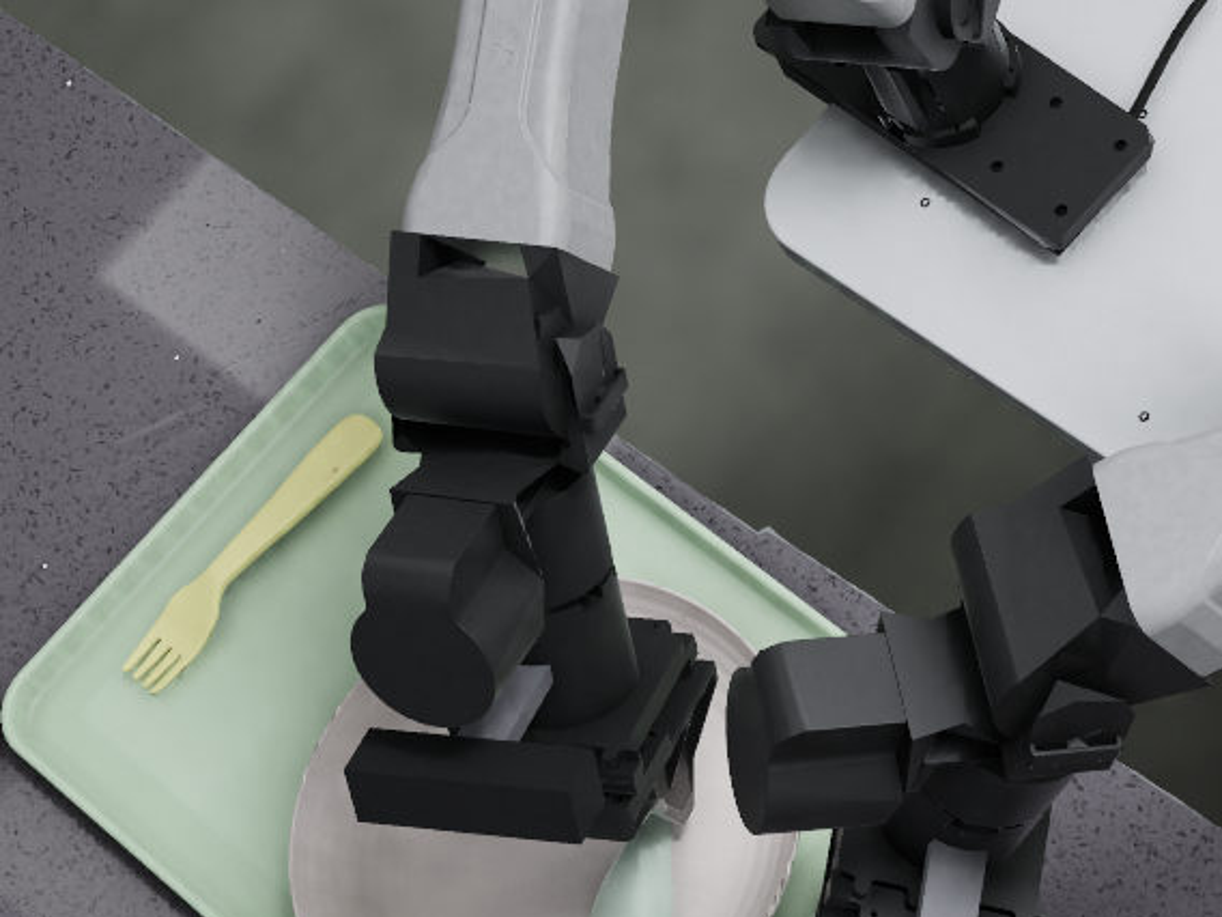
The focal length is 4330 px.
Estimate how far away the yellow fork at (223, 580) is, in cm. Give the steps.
Real span ≈ 15.0 cm
Edges: (138, 680), (365, 417)
Span in the image = √((365 − 138)² + (680 − 417)²) = 347 px
Depth = focal length × real span / span in the image = 4330 × 15.0 / 347 = 187.2 cm
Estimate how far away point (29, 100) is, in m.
2.02
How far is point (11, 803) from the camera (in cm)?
186.9
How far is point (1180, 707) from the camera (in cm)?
267.4
